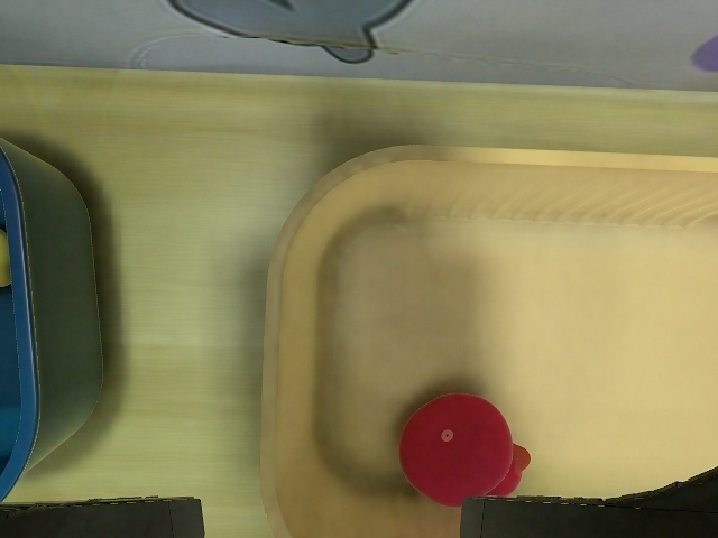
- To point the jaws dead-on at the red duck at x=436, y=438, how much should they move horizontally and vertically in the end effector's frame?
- Right 0.039 m / down 0.035 m.
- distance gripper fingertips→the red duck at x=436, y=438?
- 0.086 m.
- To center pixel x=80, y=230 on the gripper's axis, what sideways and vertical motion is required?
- Left 0.118 m / up 0.048 m.
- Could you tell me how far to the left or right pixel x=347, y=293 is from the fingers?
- Right 0.001 m.
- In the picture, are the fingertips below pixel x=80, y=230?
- Yes.
